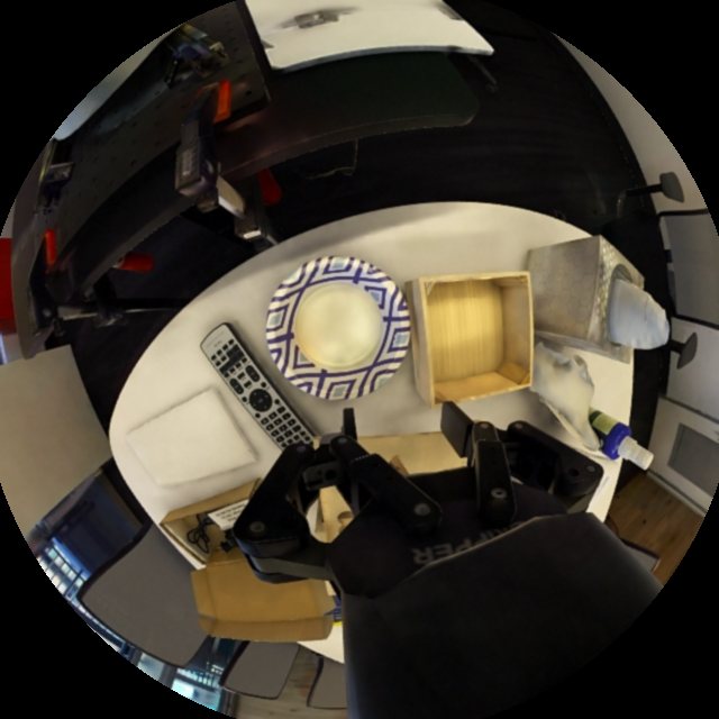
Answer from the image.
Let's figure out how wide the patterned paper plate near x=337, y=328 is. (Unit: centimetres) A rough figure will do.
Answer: About 15 centimetres across.
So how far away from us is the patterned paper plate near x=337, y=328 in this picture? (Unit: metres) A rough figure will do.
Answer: Roughly 0.29 metres from the viewpoint.
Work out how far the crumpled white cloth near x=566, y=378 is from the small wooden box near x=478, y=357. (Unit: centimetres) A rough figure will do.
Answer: Straight line: 13 centimetres.
